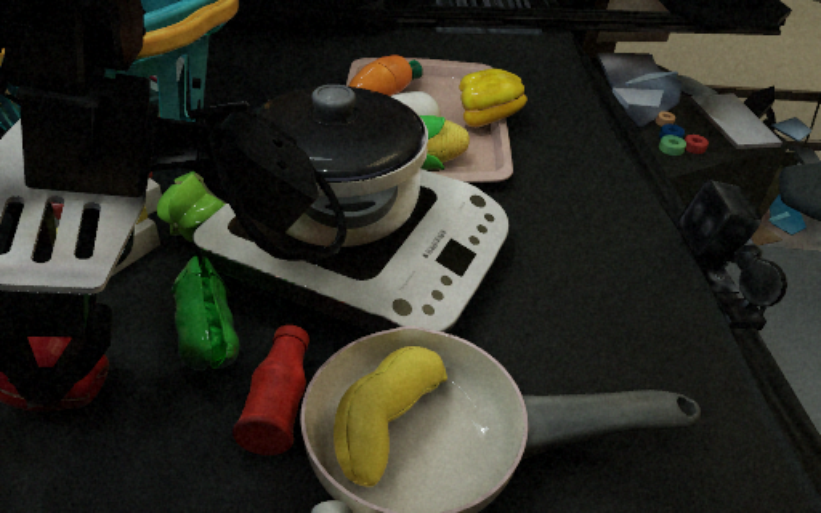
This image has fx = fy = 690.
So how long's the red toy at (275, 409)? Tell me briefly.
7.7 cm.

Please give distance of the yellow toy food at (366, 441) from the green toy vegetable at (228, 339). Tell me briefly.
I'd say 10.8 cm.

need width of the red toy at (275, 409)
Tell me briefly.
Best guess: 2.9 cm.

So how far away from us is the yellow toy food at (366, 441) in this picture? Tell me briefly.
Maybe 34.1 cm.

